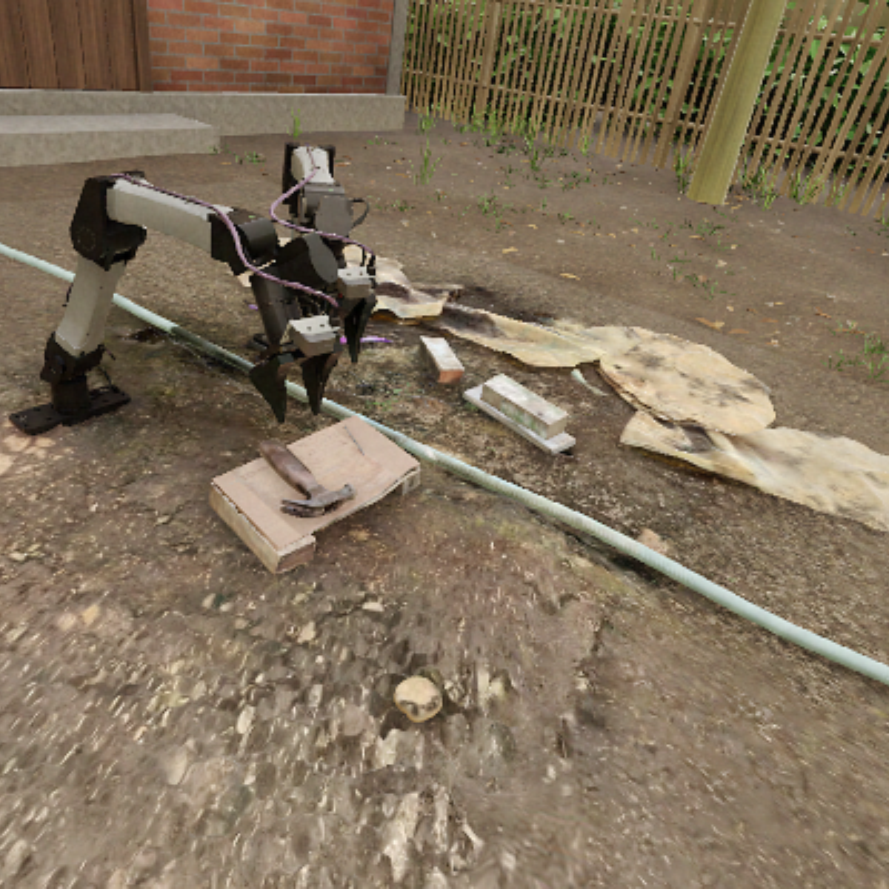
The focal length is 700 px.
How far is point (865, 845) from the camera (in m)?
0.74
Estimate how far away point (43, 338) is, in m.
1.50
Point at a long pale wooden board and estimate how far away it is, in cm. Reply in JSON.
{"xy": [554, 447], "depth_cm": 140.4}
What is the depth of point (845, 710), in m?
0.91
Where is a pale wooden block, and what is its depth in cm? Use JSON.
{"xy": [503, 398], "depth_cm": 146.9}
